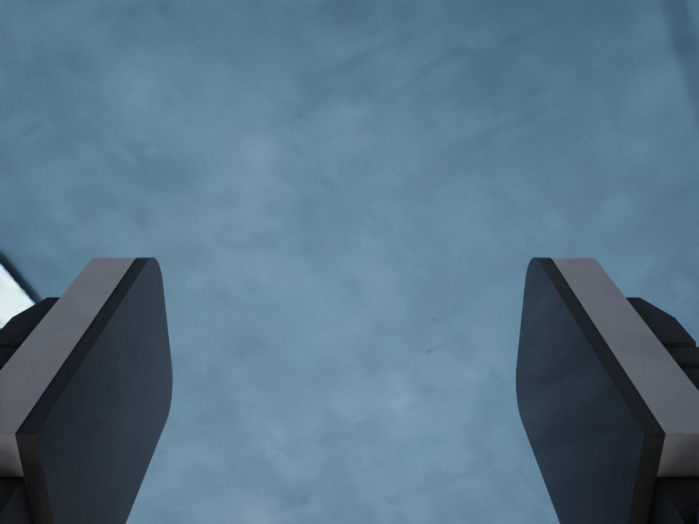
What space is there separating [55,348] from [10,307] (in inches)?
7.64

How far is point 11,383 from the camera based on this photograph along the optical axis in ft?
0.21

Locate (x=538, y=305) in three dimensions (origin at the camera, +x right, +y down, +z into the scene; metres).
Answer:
(0.022, 0.005, 0.087)

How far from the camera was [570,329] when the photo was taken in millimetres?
75

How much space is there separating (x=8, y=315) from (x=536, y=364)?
20.5 cm

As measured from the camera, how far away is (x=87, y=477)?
0.07 m

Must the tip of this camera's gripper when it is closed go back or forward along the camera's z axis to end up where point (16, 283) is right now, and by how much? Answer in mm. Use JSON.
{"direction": "forward", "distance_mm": 150}

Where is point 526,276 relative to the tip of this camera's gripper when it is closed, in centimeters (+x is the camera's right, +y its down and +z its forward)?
(2.2, -0.8, 0.1)

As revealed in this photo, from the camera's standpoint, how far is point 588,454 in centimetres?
7.0

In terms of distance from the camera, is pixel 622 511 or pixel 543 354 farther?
pixel 543 354

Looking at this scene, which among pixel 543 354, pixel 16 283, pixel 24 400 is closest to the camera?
pixel 24 400

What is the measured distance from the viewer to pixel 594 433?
0.07 meters

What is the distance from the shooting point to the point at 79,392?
6.6cm

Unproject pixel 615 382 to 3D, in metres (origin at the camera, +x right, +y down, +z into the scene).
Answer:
(0.022, 0.010, 0.063)

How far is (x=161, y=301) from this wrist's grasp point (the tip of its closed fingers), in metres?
0.02

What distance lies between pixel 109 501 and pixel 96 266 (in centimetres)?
2.6

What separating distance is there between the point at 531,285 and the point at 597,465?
0.03 m

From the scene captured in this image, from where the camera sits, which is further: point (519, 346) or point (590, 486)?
point (519, 346)

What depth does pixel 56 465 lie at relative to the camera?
0.200ft

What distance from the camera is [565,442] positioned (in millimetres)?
77

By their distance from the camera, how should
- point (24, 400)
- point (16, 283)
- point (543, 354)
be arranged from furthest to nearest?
point (16, 283) → point (543, 354) → point (24, 400)

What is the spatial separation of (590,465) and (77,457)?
0.05m

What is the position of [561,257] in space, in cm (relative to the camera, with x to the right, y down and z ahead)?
(2.5, 0.0, 8.8)

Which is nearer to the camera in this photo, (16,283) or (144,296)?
(144,296)

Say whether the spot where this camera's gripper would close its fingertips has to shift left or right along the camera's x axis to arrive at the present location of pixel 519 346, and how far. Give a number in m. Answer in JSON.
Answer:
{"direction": "right", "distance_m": 0.022}

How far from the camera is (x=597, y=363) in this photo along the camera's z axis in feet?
0.22
